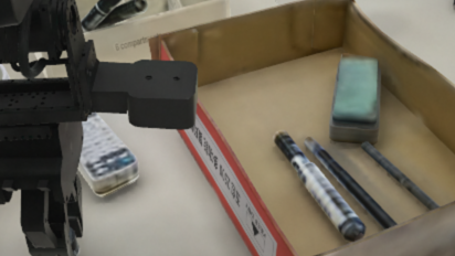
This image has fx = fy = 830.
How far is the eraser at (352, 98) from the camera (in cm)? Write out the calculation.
Physical size ≈ 4.5 cm
Edges: (333, 96), (379, 101)
Size in the image = √((379 - 333)² + (101 - 96)²) = 46 px
Depth = focal length × physical size / size in the image = 830 × 4.5 / 46 = 81.2 cm
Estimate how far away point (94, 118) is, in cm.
83.7
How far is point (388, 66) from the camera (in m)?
0.86
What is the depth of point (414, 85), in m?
0.82
